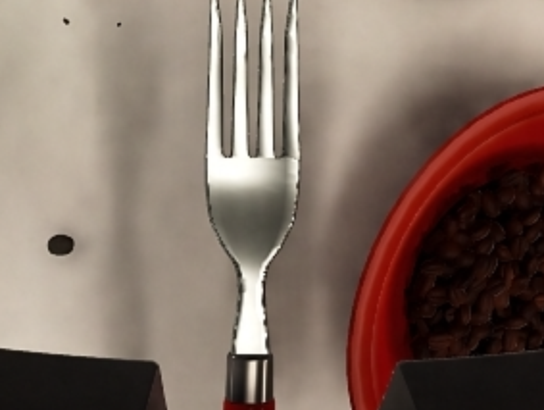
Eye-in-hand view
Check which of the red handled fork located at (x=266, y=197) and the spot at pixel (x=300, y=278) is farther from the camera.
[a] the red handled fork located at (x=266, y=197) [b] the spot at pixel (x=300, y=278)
[b] the spot at pixel (x=300, y=278)
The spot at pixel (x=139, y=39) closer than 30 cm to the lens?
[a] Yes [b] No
[a] Yes
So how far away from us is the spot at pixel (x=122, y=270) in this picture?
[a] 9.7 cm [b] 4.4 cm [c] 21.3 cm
[c] 21.3 cm
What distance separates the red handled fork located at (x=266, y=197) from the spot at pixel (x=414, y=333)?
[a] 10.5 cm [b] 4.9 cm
[a] 10.5 cm
